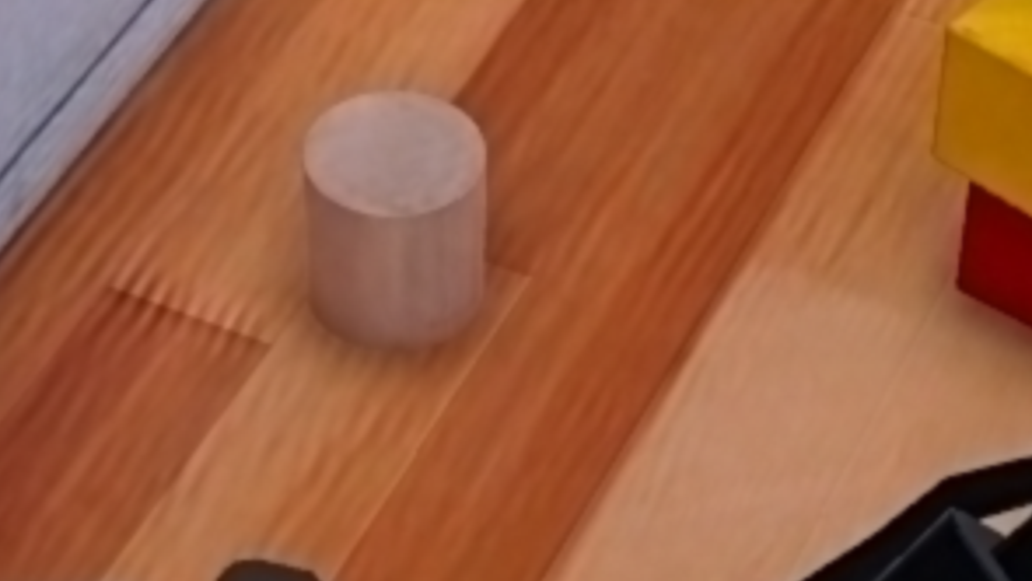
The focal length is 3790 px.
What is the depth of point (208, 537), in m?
0.57
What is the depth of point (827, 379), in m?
0.60
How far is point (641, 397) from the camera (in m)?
0.59
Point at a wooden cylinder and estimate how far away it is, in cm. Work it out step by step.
Location: (362, 250)
Opposite edges: (393, 91), (393, 353)
Size in the image = 353 − 91 = 262 px
True size ≈ 4.1 cm
Depth = focal length × true size / size in the image = 3790 × 4.1 / 262 = 59.3 cm
